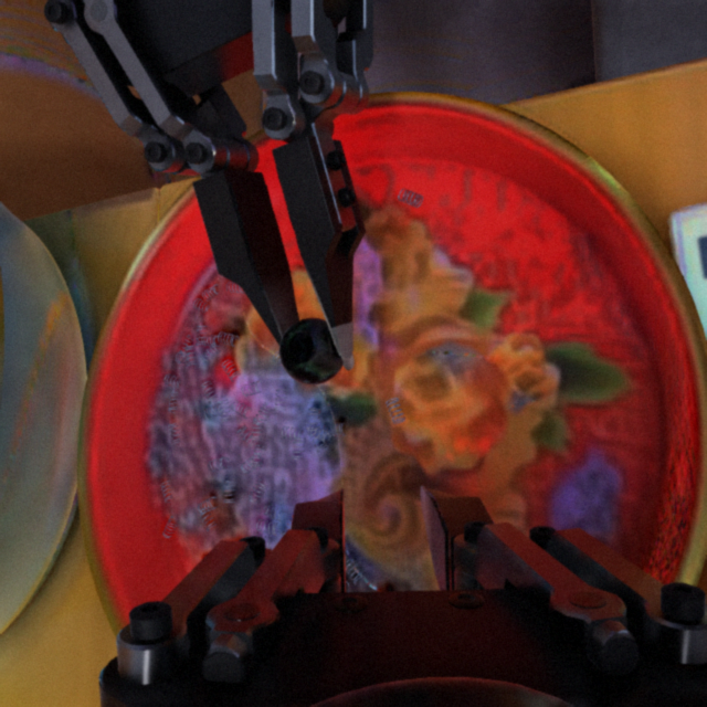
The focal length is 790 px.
Question: What's the range from the camera to the surface at (667, 531)?
Answer: 21.5 centimetres

Question: What's the range from the camera to the surface at (484, 443)?
Answer: 25.4 centimetres

Question: What's the range from the camera to the surface at (515, 628)?
Answer: 12.6 centimetres

Question: What's the range from the camera to the surface at (182, 133)?
Answer: 21.2 centimetres

Question: What's the range from the camera to the surface at (492, 673)?
Answer: 11.3 centimetres

Question: What's the range from the camera to the surface at (343, 579)?
Answer: 17.5 centimetres

